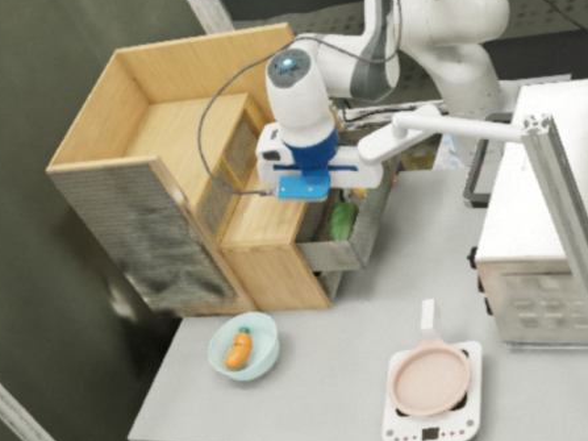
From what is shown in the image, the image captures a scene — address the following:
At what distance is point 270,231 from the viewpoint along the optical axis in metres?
1.958

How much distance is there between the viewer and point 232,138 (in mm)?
2063

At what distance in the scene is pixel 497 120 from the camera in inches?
73.53

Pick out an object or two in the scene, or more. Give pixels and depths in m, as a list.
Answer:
- light blue bowl (269, 331): 2.029 m
- pink pan (437, 362): 1.806 m

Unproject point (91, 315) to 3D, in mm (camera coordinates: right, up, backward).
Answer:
(-374, -175, -2173)

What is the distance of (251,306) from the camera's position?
2077 millimetres

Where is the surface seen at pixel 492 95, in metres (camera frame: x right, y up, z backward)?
(0.370, 0.233, -2.155)

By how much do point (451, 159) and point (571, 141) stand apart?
0.583 meters

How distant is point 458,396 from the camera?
172.6cm

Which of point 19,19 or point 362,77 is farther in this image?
point 19,19

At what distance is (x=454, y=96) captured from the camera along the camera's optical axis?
7.040 feet

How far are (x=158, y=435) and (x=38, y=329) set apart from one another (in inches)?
11.50

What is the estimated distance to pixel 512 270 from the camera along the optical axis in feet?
5.440

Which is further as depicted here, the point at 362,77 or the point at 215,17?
the point at 215,17

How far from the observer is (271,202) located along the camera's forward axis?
2.010 metres

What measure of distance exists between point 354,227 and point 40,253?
1.856 feet

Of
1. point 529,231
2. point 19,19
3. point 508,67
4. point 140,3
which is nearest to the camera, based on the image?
point 529,231

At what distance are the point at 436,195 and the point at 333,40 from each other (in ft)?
1.492
